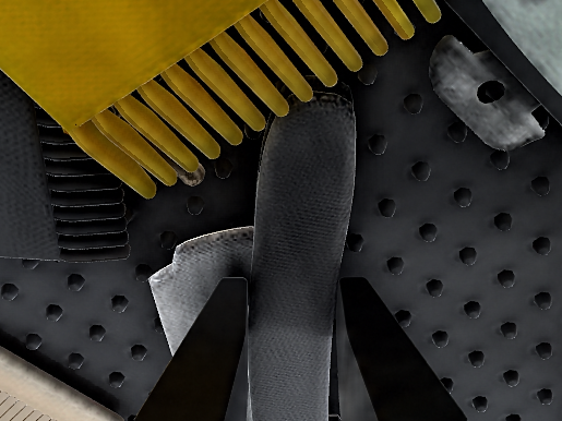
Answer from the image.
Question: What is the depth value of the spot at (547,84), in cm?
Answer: 11.5 cm

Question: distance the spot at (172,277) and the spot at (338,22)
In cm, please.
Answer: 4.6 cm

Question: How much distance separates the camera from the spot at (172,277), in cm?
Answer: 13.7 cm

